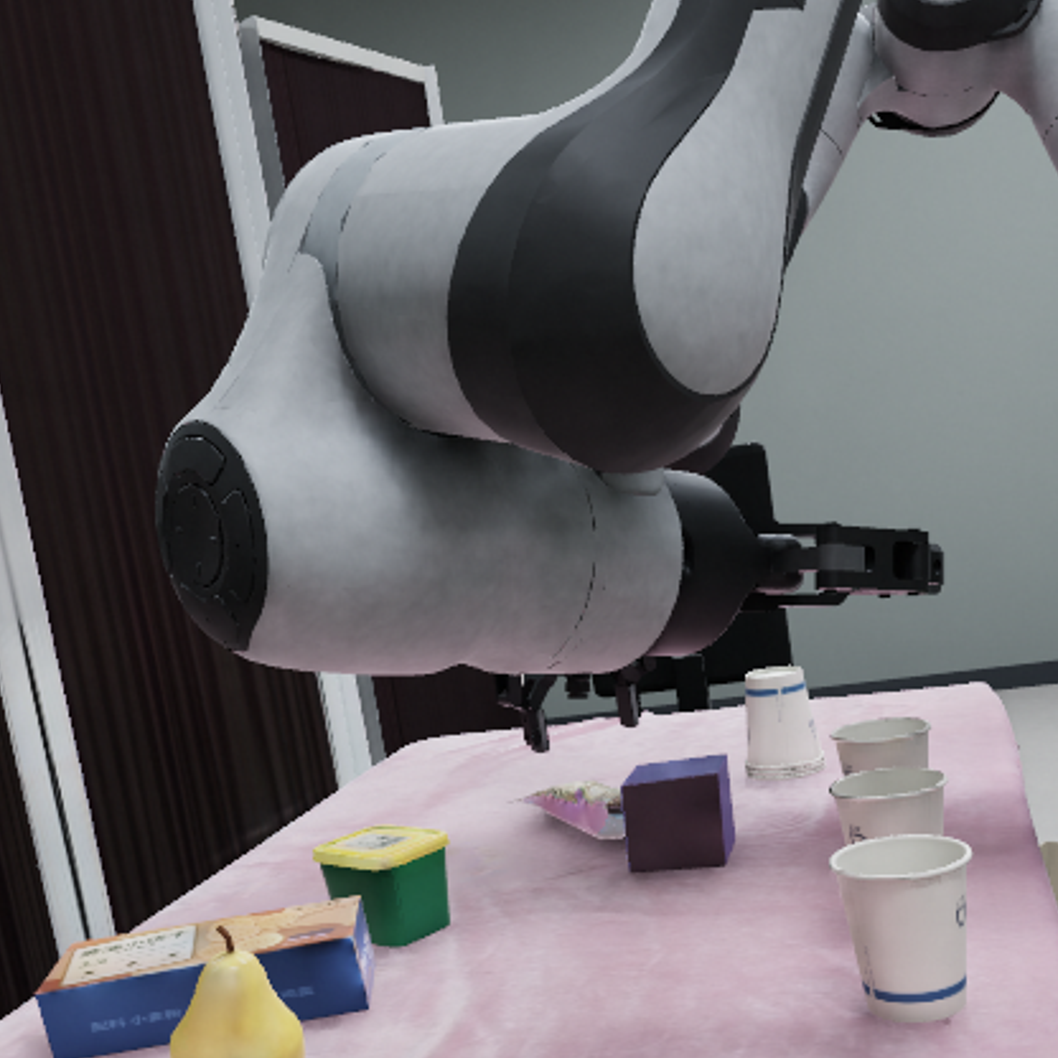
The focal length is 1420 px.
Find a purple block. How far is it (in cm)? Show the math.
Pixel: (687, 807)
Endpoints: (672, 760), (683, 869)
Size in pixels = √((683 - 672)² + (869 - 760)²) = 110 px
Actual size ≈ 8.7 cm
Depth = focal length · actual size / size in pixels = 1420 · 8.7 / 110 = 112.3 cm
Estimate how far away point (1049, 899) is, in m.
0.90
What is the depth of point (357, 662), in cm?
45.8
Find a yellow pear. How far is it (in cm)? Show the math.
Pixel: (255, 1036)
Endpoints: (191, 1006), (305, 1055)
Size in pixels = √((305 - 191)² + (1055 - 1006)²) = 124 px
Actual size ≈ 6.8 cm
Depth = focal length · actual size / size in pixels = 1420 · 6.8 / 124 = 77.9 cm
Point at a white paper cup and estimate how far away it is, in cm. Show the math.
Pixel: (916, 886)
Endpoints: (900, 837), (900, 1021)
Size in pixels = 1021 - 837 = 184 px
Actual size ≈ 10.2 cm
Depth = focal length · actual size / size in pixels = 1420 · 10.2 / 184 = 78.7 cm
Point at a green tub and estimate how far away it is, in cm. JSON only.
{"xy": [392, 911], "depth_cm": 99.1}
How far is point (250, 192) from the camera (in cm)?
186.5
